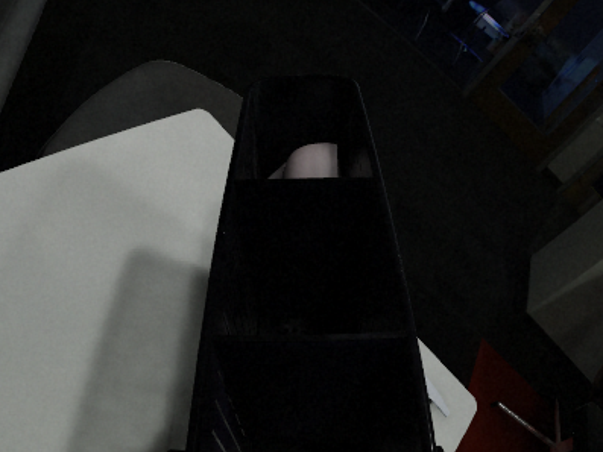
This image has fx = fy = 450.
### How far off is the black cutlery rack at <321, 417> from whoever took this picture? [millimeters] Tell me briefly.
It's about 167 mm away.

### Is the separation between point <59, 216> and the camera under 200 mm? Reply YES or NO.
NO

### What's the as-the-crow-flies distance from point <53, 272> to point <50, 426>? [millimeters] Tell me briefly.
Just about 106 mm.

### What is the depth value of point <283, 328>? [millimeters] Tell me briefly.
Roughly 238 mm from the viewpoint.

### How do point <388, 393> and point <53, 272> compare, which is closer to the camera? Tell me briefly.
That's point <388, 393>.

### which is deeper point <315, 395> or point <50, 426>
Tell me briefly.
The more distant is point <50, 426>.

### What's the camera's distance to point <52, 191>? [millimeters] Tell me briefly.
About 306 mm.

